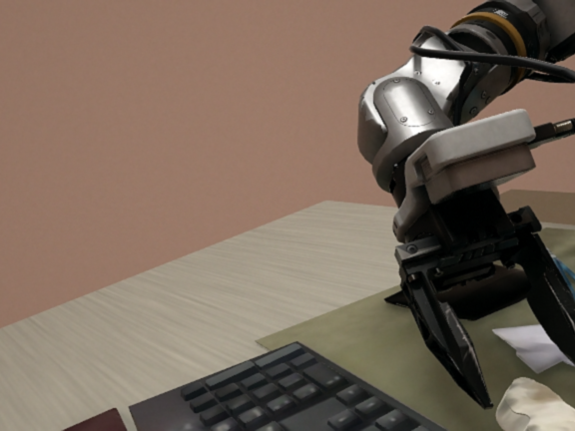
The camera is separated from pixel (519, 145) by 0.26 m.
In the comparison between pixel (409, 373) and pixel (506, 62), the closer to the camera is pixel (506, 62).
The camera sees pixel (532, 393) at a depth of 0.29 m.
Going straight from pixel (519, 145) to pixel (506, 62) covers 0.07 m.
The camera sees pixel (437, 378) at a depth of 0.37 m.
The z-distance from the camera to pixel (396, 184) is 0.35 m.
